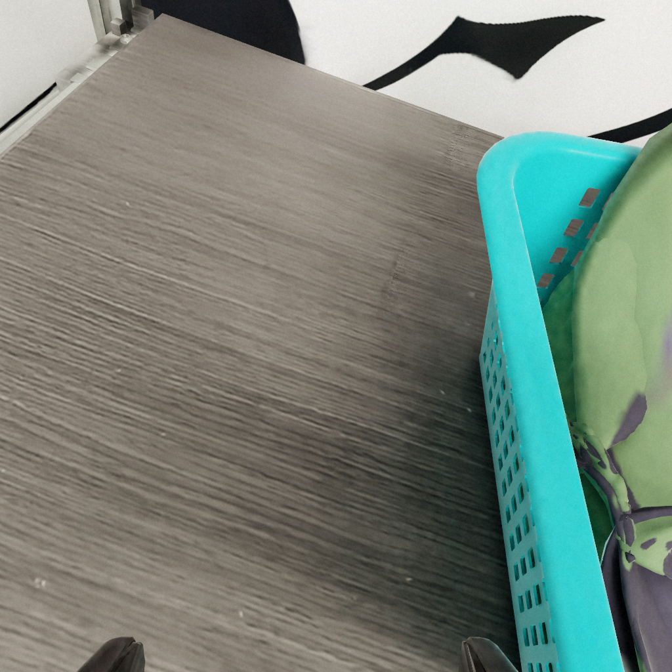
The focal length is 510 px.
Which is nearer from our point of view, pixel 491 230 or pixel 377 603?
pixel 491 230

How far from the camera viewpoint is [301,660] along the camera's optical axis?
0.18 meters

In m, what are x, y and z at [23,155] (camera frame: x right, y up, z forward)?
(-0.175, 0.101, 0.283)

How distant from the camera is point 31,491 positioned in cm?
19.3

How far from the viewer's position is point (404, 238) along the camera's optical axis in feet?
0.98

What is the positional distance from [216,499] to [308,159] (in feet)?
0.71

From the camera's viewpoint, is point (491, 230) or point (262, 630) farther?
point (262, 630)

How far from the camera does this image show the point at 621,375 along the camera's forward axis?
0.16m

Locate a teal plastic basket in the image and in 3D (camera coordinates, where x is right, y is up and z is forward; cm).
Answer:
(541,163), at (7.9, 6.6, 19.4)

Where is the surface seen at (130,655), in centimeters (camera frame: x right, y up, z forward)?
(-3.3, -5.1, 8.0)

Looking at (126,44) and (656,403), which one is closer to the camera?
(656,403)

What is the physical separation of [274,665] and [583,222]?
210 mm

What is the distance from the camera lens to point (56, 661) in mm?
167

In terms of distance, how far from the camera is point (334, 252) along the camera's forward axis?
0.28 m

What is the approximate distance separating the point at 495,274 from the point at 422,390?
0.10 metres

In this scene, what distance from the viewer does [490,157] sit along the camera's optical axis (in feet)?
0.59

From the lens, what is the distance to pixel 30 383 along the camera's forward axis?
215 mm

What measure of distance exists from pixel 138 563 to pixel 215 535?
2.9 cm
